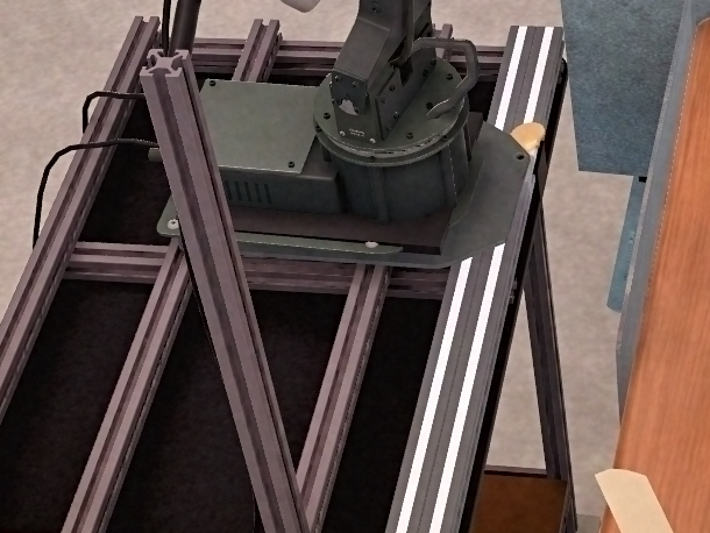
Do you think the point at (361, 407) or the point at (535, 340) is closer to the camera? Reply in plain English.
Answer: The nearer to the camera, of the point at (361, 407) and the point at (535, 340), is the point at (361, 407).
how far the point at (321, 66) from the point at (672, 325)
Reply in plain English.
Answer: The straight-line distance between the point at (321, 66) and the point at (672, 325) is 1.3 feet.
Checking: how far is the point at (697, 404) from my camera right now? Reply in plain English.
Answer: From the viewpoint of this photo, the point at (697, 404) is 4.3 feet away.
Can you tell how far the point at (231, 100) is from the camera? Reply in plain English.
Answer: From where the picture was taken, the point at (231, 100) is about 4.9 feet away.
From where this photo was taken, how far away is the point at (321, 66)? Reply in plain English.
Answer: The point at (321, 66) appears at a camera distance of 5.4 feet.
